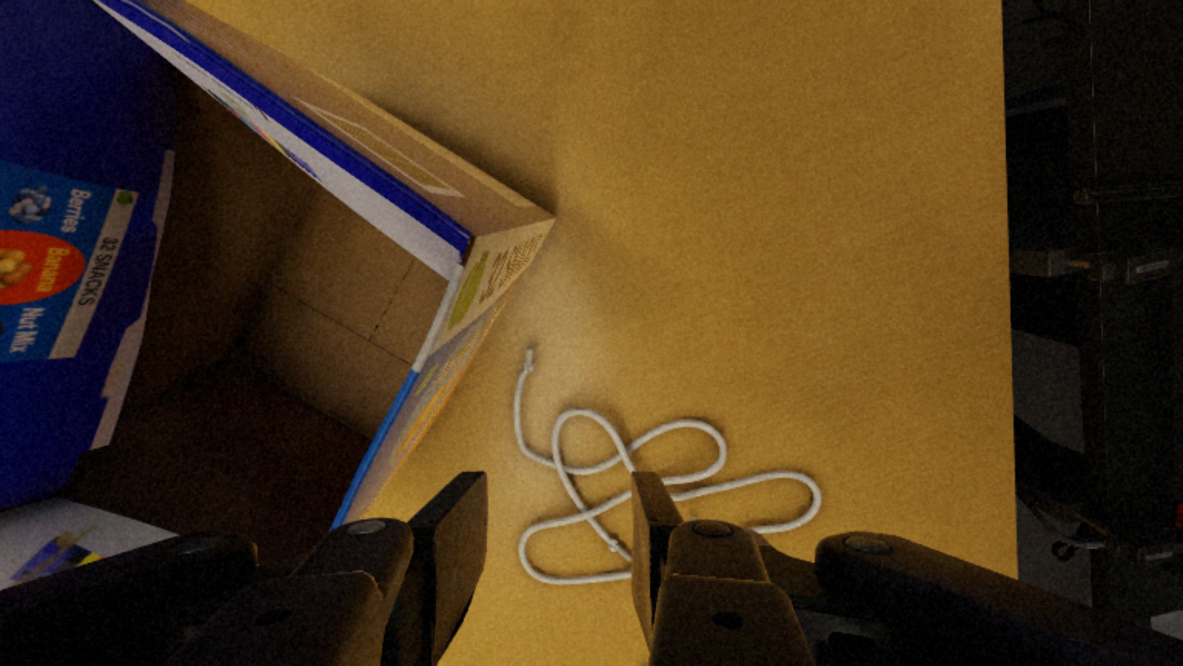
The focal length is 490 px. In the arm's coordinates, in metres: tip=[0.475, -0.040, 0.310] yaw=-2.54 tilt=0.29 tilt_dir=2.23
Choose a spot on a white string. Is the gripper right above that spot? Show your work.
White string: at (581, 410)
Where the gripper would land: (575, 297)
Gap right in the image ≈ 0.005 m
Gap up in the image ≈ -0.087 m
Image right, in the arm's axes = (cos(yaw), sin(yaw)) = (cos(-2.54), sin(-2.54)) = (-0.824, -0.566)
Image up, in the arm's axes = (-sin(yaw), cos(yaw)) = (0.566, -0.824)
Move = gap right × image right + gap up × image up = 0.005 × (-0.824, -0.566) + (-0.087) × (0.566, -0.824) = (-0.053, 0.069) m
Target = tip + move = (0.475, -0.040) + (-0.053, 0.069) = (0.422, 0.029) m
Distance to move = √((-0.053)² + 0.069²) = 0.087 m
Lined up (within 0.02 m)? 0.087 ≥ 0.02, so no
